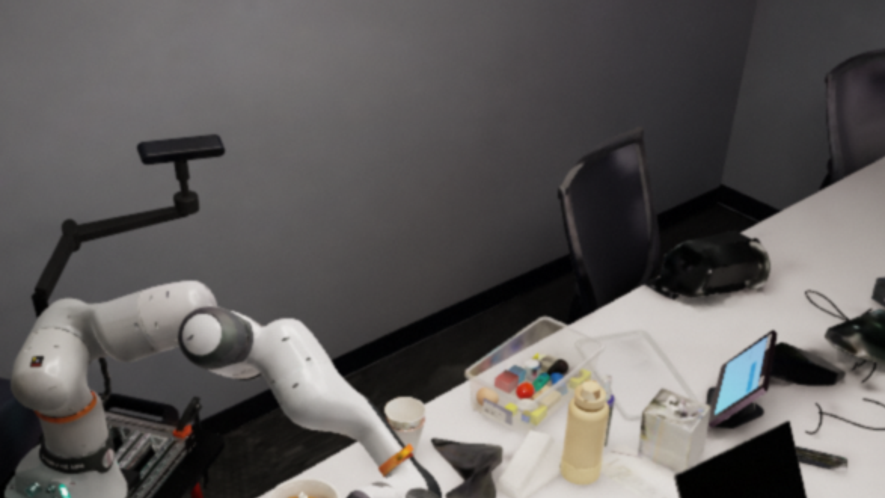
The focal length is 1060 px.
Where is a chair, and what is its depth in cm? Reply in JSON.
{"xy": [603, 264], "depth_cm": 319.3}
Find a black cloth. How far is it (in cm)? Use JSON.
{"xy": [484, 492], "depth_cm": 231.5}
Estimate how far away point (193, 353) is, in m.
1.710
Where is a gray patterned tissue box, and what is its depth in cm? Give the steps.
Location: (676, 436)
Edge pixels: (660, 465), (685, 397)
Apparent size = √((685 - 660)² + (465 - 397)²) = 72 px
Real size ≈ 16.9 cm
Depth = focal length × real size / apparent size = 1060 × 16.9 / 72 = 248.8 cm
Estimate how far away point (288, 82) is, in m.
3.103
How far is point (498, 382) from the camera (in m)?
2.636
